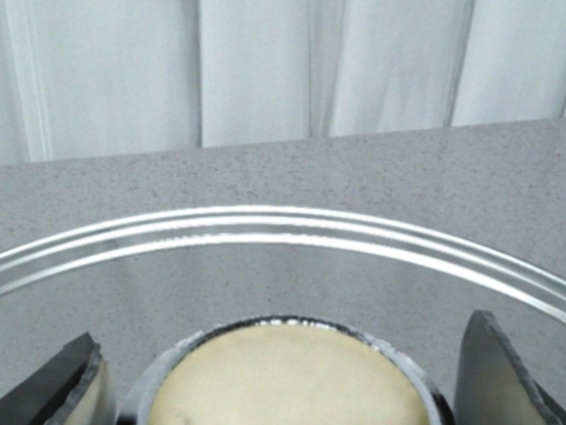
Along the camera's viewing axis, the spot at pixel (537, 253) is 492 mm out.
Measured from the camera, the spot at pixel (238, 364) is 114 mm away.
As far as I can tell, the spot at pixel (543, 166) is 570 mm from the camera.
The distance from the camera to the spot at pixel (416, 415) is 109 mm.
The distance from the camera to the spot at pixel (18, 210) is 502 mm.
In this image, the depth of the spot at pixel (159, 104) is roughly 564 mm.
The scene depth at the spot at pixel (206, 120) is 562 mm.
